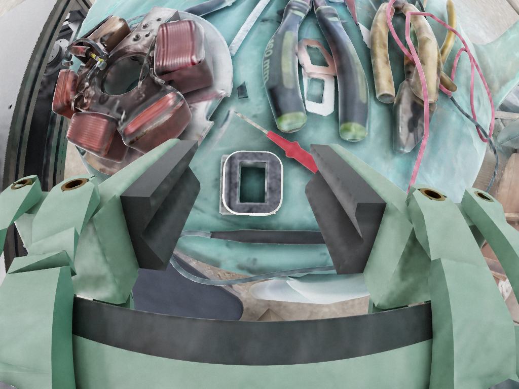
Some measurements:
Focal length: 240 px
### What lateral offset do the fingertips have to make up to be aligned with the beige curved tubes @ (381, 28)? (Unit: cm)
right 9.7

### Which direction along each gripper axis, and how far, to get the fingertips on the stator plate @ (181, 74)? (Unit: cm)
left 3.5; up 3.9; forward 2.7

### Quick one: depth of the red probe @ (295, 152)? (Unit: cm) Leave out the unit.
13.2

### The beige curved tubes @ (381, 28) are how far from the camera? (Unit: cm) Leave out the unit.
14.0

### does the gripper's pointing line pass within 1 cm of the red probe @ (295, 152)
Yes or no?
no

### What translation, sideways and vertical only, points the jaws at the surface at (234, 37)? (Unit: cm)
left 1.3; up 6.7

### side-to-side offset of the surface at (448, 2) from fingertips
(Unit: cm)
right 19.6

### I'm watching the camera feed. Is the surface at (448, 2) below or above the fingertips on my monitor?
above

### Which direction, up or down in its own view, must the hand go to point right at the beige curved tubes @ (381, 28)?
up

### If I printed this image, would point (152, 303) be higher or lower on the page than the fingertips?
lower

